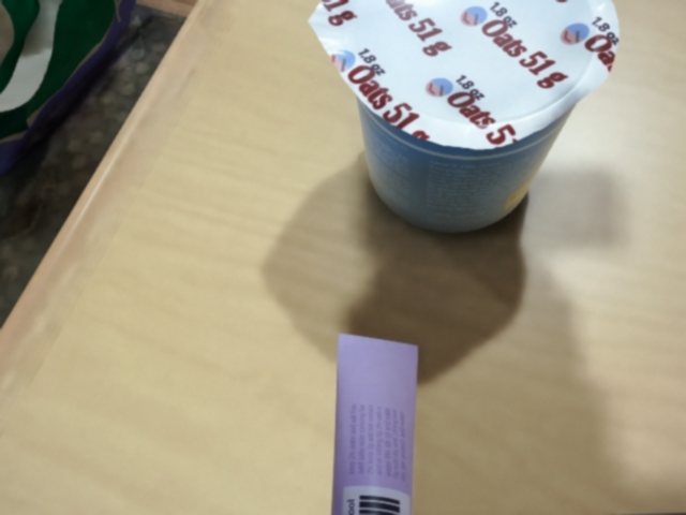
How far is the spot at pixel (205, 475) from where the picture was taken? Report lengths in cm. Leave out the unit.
26.6
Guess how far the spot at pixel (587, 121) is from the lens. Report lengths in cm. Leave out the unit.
32.4
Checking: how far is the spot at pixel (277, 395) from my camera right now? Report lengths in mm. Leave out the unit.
278
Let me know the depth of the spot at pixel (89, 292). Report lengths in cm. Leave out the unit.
29.9
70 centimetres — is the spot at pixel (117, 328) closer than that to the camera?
yes
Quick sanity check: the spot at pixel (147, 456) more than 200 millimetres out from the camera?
yes
